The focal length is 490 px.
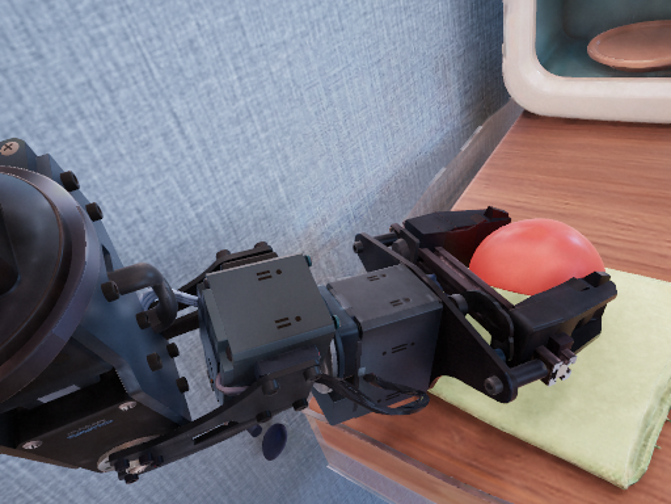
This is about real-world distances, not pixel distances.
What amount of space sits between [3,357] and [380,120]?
33.4 cm

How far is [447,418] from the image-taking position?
0.696 feet

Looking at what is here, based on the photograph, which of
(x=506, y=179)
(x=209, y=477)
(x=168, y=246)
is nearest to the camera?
(x=168, y=246)

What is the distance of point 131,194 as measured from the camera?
27.1cm

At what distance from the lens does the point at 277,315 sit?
0.13m

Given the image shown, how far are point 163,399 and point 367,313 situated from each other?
7.0 centimetres

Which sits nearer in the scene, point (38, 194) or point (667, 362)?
point (38, 194)

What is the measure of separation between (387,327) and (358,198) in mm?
235

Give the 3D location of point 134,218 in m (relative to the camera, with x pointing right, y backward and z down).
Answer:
(-0.113, -0.277, -0.019)

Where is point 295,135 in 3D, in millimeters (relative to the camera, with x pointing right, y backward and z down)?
(-27, -329, -77)

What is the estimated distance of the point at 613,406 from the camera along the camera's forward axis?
191 mm

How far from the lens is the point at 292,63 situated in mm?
308

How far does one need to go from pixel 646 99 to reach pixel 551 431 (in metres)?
0.26

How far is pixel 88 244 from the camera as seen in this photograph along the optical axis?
8.5 centimetres

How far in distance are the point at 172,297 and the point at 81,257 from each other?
4.9 cm

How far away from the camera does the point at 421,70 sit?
385mm

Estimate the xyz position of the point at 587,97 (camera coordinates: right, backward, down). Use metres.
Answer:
(0.182, -0.356, -0.111)

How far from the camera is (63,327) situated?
7.9cm

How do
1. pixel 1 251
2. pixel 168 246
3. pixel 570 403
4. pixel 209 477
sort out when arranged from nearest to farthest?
pixel 1 251 → pixel 570 403 → pixel 168 246 → pixel 209 477

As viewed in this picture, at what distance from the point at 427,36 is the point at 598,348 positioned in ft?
0.87

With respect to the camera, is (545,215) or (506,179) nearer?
(545,215)

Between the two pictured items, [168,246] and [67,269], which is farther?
[168,246]

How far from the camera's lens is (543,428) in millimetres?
191
